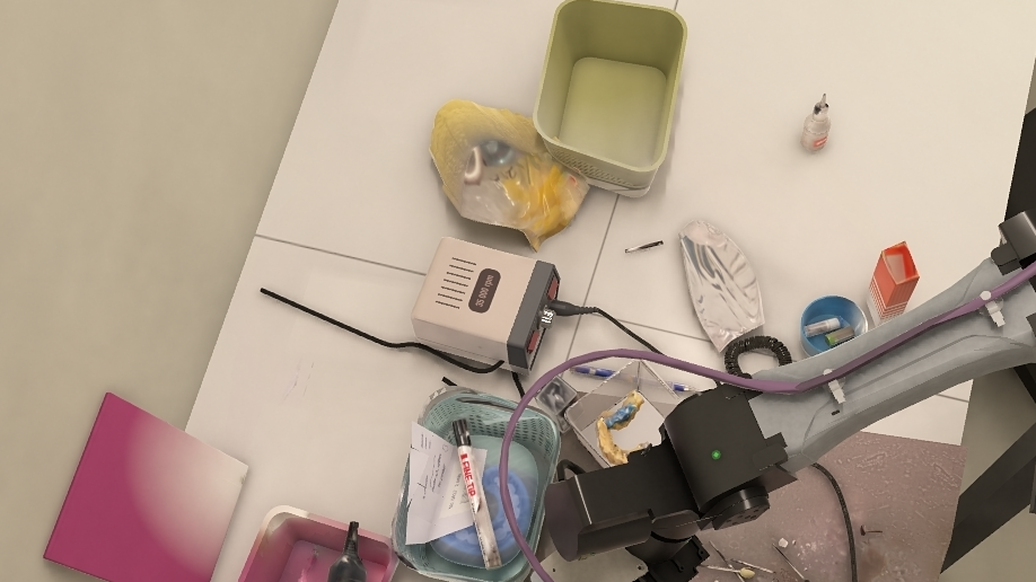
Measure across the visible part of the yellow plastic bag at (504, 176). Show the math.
True span ≈ 18.5 cm
Edges: (443, 106), (555, 234)
Apparent span = √((555 − 443)² + (234 − 106)²) = 170 px
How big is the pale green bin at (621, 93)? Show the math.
True span ≈ 19.1 cm
Edges: (590, 183), (623, 2)
Apparent span = √((623 − 590)² + (183 − 2)²) = 184 px
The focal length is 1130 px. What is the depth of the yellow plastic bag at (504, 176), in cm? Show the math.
Distance = focal length × true span ÷ apparent span = 1130 × 18.5 ÷ 170 = 123.0 cm
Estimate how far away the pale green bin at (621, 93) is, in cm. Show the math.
Distance = focal length × true span ÷ apparent span = 1130 × 19.1 ÷ 184 = 117.3 cm
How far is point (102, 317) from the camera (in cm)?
95.3
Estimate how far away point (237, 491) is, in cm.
111.2
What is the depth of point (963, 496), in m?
1.39
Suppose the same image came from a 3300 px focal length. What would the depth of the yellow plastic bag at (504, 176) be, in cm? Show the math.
Distance = focal length × true span ÷ apparent span = 3300 × 18.5 ÷ 170 = 359.1 cm
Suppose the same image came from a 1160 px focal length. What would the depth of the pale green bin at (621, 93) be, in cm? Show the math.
Distance = focal length × true span ÷ apparent span = 1160 × 19.1 ÷ 184 = 120.4 cm
